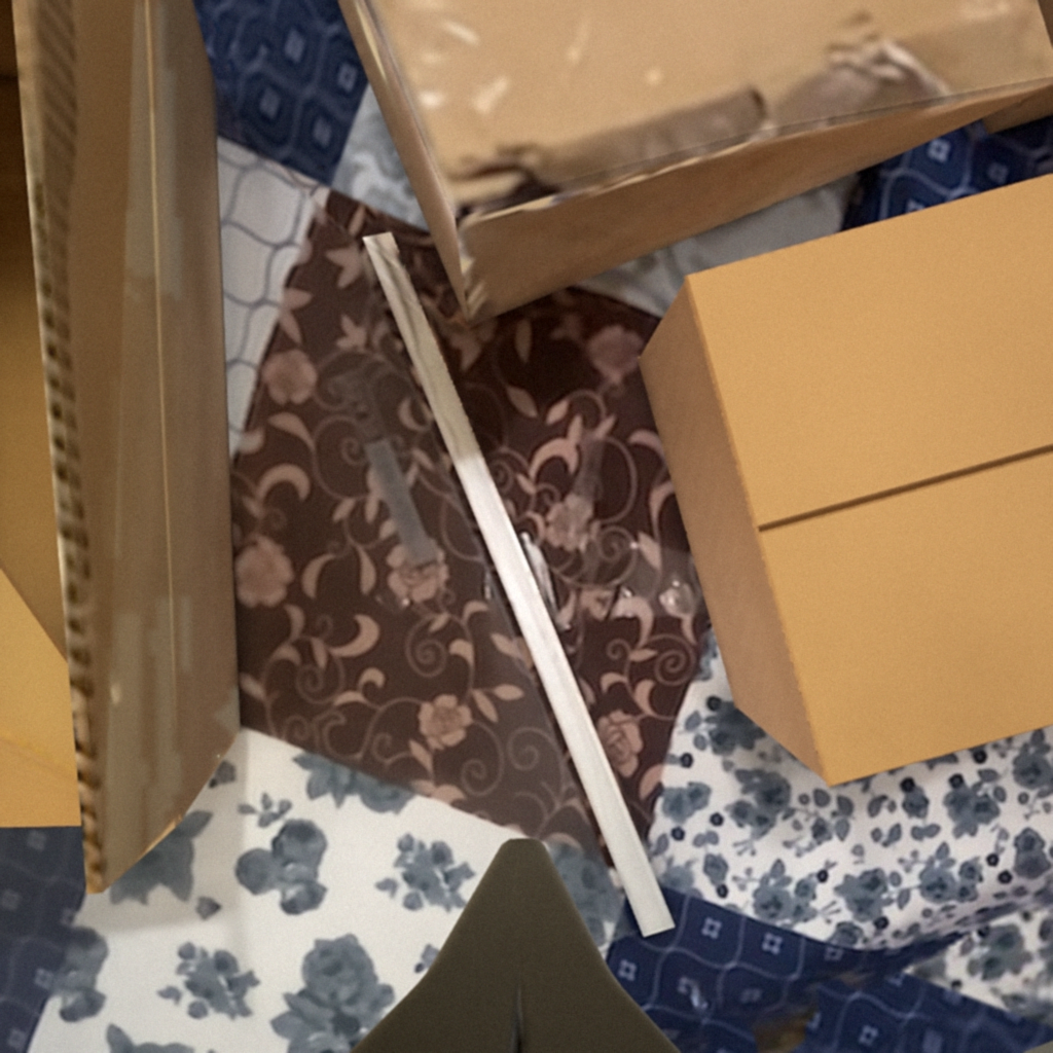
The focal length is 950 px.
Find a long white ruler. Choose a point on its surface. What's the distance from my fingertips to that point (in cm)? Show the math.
Where the fingertips would meet: pixel (522, 881), depth ≈ 11.2 cm
Long white ruler: pixel (551, 660), depth ≈ 39.4 cm
Forward = object depth − fingertip depth = 39.4 − 11.2 = 28.2 cm
Right of the fingertips ≈ 1.1 cm
Down from the fingertips ≈ 1.4 cm
Total distance = √(forward² + right² + down²) = √(28.2² + 1.1² + 1.4²) = 28.3 cm
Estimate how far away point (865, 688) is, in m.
0.272
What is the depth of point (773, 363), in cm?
27.3
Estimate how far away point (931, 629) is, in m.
0.272
